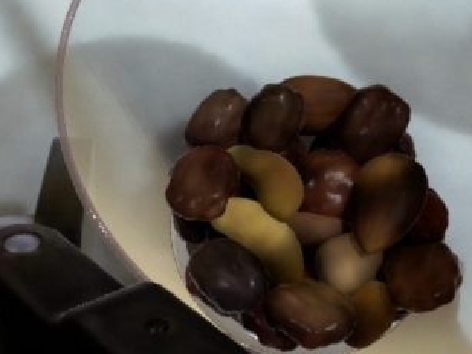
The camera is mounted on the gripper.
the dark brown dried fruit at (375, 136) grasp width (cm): 1.3
